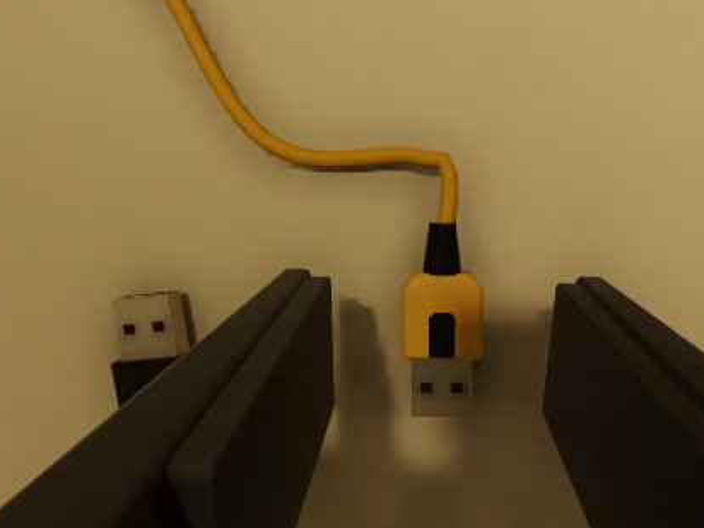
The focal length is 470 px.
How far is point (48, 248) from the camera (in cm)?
9.7
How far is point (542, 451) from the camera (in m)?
0.101
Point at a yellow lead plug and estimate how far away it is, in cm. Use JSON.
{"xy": [446, 327], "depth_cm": 9.0}
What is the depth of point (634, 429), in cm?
4.3
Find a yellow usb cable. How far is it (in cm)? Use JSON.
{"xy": [311, 161], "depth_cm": 9.0}
